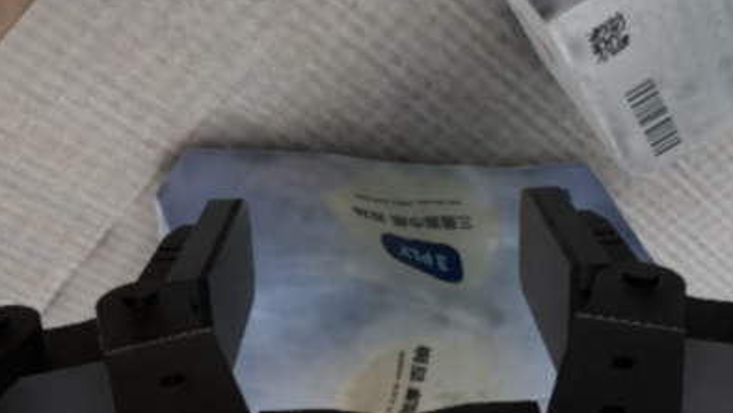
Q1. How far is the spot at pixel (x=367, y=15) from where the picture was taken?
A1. 34.6 centimetres

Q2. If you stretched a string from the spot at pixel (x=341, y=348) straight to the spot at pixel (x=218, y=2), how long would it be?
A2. 15.2 centimetres

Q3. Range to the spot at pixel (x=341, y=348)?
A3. 33.2 centimetres

